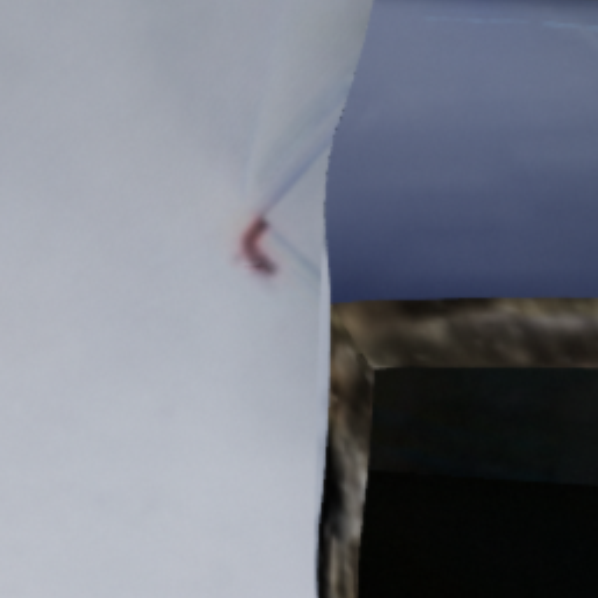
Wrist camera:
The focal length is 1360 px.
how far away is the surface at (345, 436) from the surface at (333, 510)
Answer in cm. 0.7 centimetres
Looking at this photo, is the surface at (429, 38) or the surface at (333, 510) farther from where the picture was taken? the surface at (429, 38)
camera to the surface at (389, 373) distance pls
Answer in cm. 26.2 centimetres
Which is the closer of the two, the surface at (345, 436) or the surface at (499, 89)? the surface at (345, 436)
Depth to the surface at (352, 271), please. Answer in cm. 9.7 centimetres
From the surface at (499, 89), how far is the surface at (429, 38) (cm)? 3.9 centimetres
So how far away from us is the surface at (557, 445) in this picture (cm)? 26.5 centimetres
